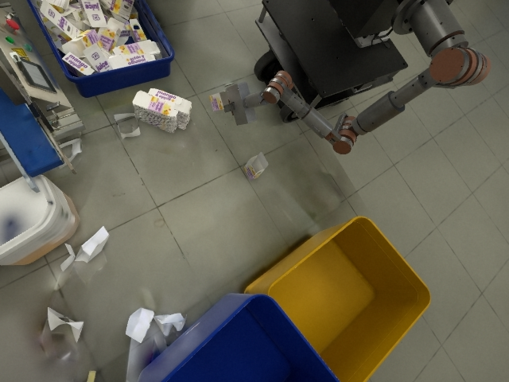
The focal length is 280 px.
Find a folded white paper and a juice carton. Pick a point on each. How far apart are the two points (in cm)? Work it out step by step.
Folded white paper: at (88, 253), depth ≈ 96.0 cm
Juice carton: at (67, 34), depth ≈ 109.5 cm
Gap across the image ≈ 82.9 cm
Depth gap = 109.5 - 96.0 = 13.5 cm
Distance = √(gap across the image² + depth gap²) = √(82.9² + 13.5²) = 84.0 cm
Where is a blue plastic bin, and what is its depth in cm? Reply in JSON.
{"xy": [110, 83], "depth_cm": 115.9}
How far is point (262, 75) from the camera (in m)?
1.435
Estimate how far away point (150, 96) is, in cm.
112.9
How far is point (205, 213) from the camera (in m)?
1.173
